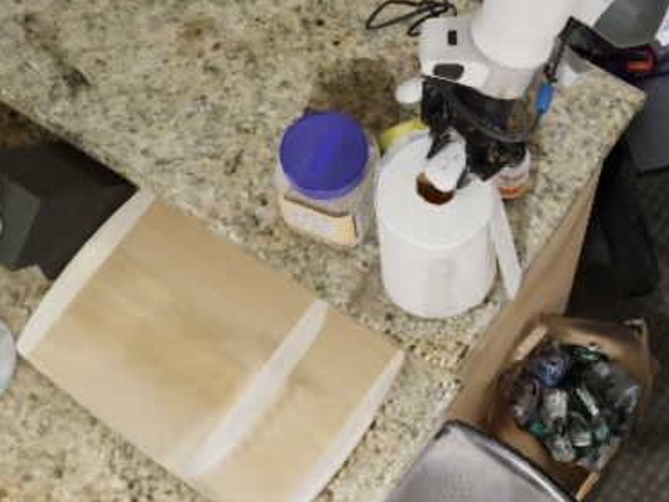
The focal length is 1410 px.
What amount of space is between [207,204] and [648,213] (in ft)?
4.161

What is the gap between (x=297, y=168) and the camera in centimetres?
178.1

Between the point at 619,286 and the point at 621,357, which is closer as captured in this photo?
the point at 621,357

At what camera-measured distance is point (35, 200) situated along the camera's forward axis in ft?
6.148

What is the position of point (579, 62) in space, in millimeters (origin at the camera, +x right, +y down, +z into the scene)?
(267, -205, 1537)

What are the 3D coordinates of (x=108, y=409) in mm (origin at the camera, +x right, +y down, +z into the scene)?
(-314, 220, 1955)

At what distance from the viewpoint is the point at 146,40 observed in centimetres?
206.3

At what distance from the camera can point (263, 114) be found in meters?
2.006

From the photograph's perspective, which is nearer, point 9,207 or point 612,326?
point 9,207

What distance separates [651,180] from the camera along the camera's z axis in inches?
116.06

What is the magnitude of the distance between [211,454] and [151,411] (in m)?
0.106

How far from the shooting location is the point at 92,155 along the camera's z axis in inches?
79.47

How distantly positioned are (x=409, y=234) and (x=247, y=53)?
0.541m

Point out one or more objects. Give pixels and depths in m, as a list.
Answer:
- white paper towel roll (452, 274): 1.726 m

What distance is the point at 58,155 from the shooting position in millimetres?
2042

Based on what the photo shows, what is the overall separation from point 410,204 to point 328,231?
0.250 m

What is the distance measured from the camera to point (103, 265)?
2.035 meters

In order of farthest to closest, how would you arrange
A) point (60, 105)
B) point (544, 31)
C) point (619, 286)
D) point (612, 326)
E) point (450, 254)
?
1. point (619, 286)
2. point (612, 326)
3. point (60, 105)
4. point (450, 254)
5. point (544, 31)
